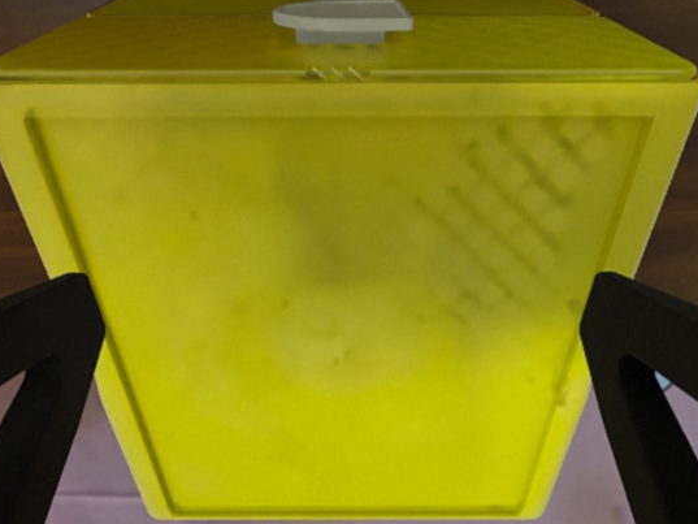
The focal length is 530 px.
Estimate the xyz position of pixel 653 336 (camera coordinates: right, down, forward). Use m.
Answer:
(0.043, 0.011, 0.075)

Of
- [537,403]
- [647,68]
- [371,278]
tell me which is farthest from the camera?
[537,403]

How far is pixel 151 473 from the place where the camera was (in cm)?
22.7

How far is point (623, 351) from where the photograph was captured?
3.26 inches

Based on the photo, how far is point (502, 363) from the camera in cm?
19.0

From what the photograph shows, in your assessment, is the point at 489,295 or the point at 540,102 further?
the point at 489,295

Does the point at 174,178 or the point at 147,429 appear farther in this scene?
the point at 147,429

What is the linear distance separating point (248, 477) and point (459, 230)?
15.0 cm

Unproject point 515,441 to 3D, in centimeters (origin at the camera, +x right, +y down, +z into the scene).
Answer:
(6.8, 7.3, 21.6)

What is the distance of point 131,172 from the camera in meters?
0.15

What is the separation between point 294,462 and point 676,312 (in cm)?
18.7

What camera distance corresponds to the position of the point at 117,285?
17.0cm

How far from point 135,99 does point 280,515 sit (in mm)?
197

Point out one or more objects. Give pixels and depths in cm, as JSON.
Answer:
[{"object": "yellow drawer box", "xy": [298, 176], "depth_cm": 14.7}]

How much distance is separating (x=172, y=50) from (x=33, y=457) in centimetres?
11.2

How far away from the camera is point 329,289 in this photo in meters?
0.17

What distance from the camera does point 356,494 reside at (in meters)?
0.24

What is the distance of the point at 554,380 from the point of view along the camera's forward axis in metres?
0.20
